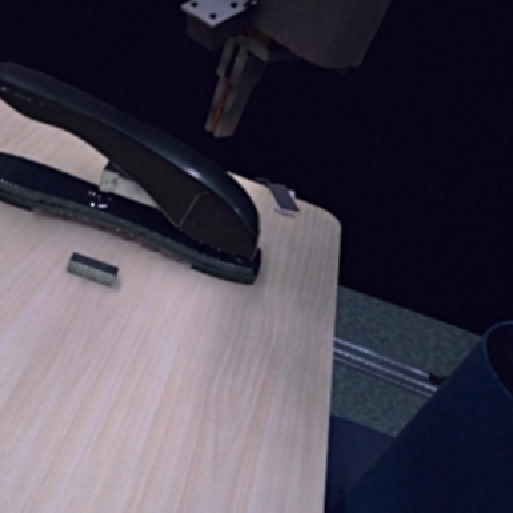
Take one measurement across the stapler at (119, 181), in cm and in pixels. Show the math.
Actual span ≈ 8.2 cm
Opposite edges: (104, 225), (141, 121)
Span in the image = √((141 - 104)² + (225 - 121)²) = 110 px
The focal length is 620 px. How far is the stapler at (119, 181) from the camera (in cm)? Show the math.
Depth = focal length · actual span / span in the image = 620 · 8.2 / 110 = 46.2 cm
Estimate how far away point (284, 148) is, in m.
1.53
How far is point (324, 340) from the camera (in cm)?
45.6
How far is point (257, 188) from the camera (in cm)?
60.6
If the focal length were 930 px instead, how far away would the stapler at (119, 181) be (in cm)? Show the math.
Depth = focal length · actual span / span in the image = 930 · 8.2 / 110 = 69.3 cm
